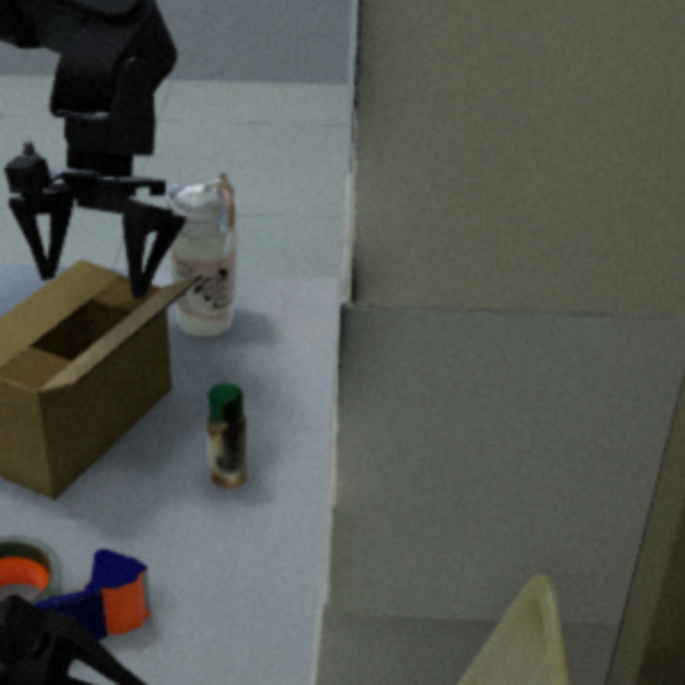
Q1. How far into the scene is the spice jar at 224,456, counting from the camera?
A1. around 1.027 m

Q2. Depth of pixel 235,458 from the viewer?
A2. around 1.031 m

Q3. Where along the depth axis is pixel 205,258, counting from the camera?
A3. around 1.188 m

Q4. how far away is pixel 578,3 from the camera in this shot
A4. around 0.467 m

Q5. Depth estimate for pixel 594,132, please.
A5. around 0.498 m

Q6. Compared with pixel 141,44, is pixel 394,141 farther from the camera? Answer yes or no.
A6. no

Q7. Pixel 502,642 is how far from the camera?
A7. around 0.637 m

